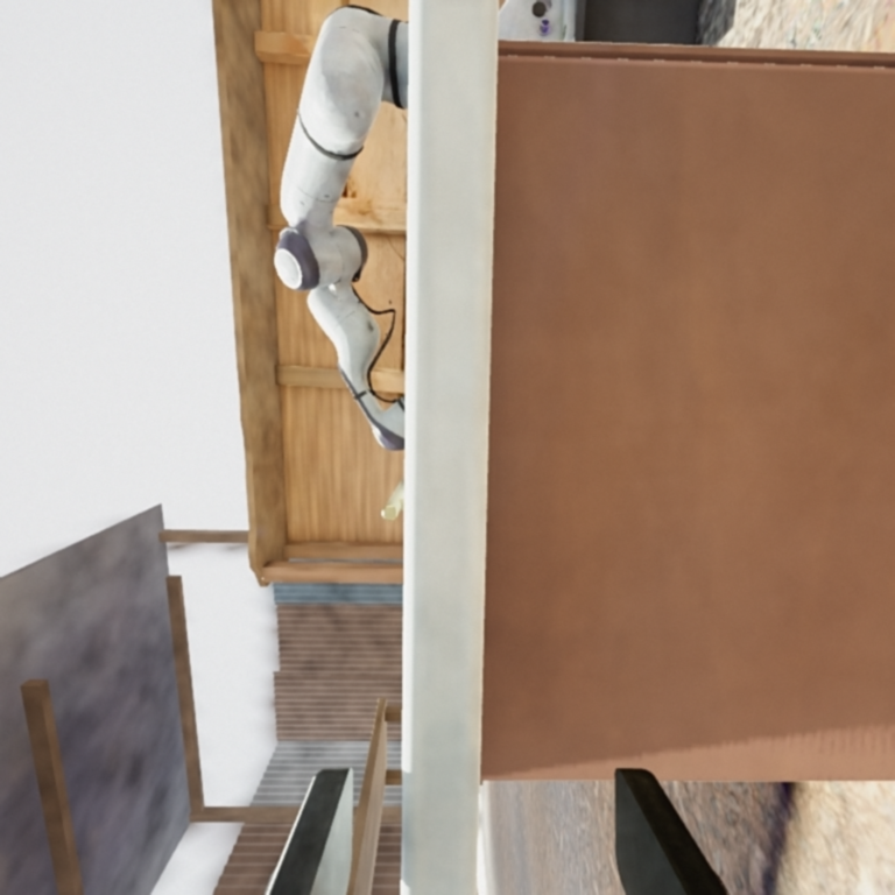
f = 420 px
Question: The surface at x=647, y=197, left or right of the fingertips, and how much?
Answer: Right: 4.8 centimeters.

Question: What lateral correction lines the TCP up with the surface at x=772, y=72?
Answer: Right: 8.1 centimeters.

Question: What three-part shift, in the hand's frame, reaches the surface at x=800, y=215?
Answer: Right: 9.1 centimeters / up: 14.2 centimeters / forward: 2.0 centimeters.

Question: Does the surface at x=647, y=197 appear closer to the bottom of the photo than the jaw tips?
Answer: No.

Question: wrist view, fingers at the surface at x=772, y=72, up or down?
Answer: Up.

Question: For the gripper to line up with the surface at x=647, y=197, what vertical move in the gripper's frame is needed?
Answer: Up: 14.6 centimeters.

